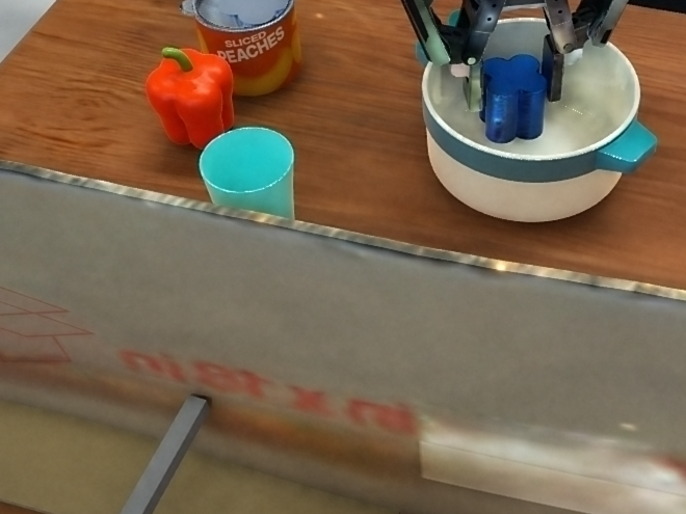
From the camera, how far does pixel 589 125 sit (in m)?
0.667

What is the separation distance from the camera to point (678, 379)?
0.434 metres

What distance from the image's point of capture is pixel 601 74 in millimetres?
647

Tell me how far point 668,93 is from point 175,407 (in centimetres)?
36.3

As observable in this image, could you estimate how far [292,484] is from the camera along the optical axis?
2.140 feet

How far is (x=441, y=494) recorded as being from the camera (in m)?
0.601

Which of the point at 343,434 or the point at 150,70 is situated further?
the point at 150,70

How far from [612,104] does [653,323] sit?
282 millimetres

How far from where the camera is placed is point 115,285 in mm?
507

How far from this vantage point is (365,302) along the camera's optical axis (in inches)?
17.66

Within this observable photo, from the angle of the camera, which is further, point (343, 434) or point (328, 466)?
point (328, 466)

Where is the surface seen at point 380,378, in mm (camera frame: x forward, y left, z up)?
(513, -18, -56)

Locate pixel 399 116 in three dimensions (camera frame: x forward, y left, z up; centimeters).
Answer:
(68.8, -3.6, 8.9)

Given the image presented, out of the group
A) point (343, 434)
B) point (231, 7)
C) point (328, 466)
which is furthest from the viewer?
point (231, 7)

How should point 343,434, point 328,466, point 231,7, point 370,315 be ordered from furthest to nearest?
point 231,7 → point 328,466 → point 343,434 → point 370,315

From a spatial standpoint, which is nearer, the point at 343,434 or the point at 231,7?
the point at 343,434

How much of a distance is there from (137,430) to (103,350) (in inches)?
4.21

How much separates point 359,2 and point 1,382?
0.344 m

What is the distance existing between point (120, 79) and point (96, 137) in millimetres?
56

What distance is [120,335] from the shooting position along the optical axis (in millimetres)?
559

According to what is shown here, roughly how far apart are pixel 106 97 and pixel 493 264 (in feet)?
1.308

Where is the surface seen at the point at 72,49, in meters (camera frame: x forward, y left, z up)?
(0.753, 0.182, 0.141)

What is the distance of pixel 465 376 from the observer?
481 millimetres
